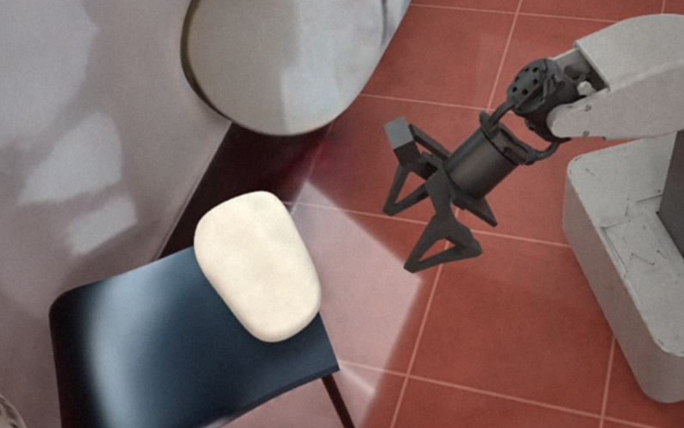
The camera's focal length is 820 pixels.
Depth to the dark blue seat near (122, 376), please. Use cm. 143 centimeters
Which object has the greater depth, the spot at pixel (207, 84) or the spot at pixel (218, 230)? The spot at pixel (207, 84)
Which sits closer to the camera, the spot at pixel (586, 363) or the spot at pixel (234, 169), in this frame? The spot at pixel (586, 363)
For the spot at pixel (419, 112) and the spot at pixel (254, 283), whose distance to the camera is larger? The spot at pixel (419, 112)
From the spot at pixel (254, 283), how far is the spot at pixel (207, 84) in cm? 73 centimeters
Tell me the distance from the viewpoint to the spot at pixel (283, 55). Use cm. 217 centimeters
